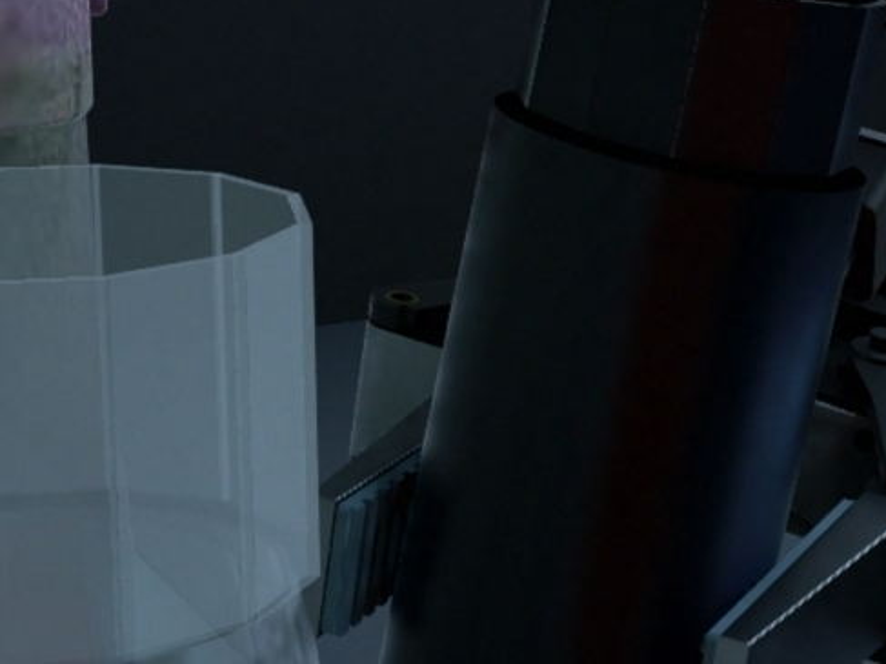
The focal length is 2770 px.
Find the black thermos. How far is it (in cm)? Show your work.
Pixel: (648, 51)
Endpoints: (454, 285), (823, 361)
Span in pixels = sqrt((823 - 454)^2 + (361 - 285)^2) = 377 px
Physical span: about 5.6 cm
Distance = focal length * physical span / span in pixels = 2770 * 5.6 / 377 = 41.1 cm
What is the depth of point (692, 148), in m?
0.395
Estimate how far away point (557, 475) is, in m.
0.403
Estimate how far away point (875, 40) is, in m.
0.413
